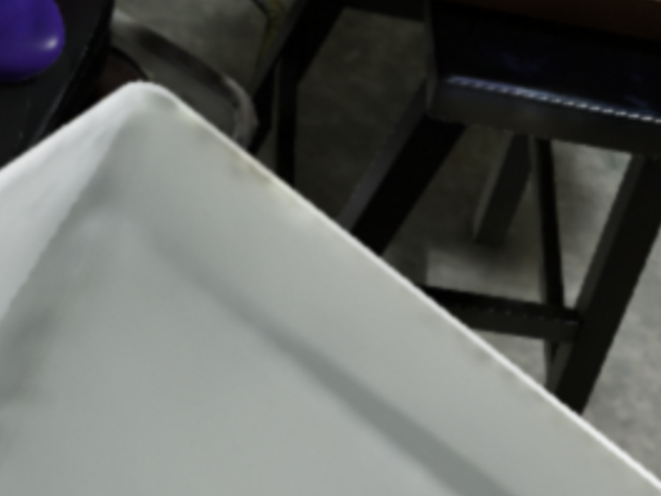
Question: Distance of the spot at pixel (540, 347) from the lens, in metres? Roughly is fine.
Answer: 1.9

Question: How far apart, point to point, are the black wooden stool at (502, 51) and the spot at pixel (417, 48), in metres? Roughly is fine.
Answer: 1.0

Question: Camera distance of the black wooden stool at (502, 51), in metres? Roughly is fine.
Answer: 1.2

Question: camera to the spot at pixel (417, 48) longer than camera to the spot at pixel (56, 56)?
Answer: yep

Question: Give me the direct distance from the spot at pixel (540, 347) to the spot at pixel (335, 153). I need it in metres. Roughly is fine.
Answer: 0.3

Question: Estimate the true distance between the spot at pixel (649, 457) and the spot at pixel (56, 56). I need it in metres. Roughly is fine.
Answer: 0.8

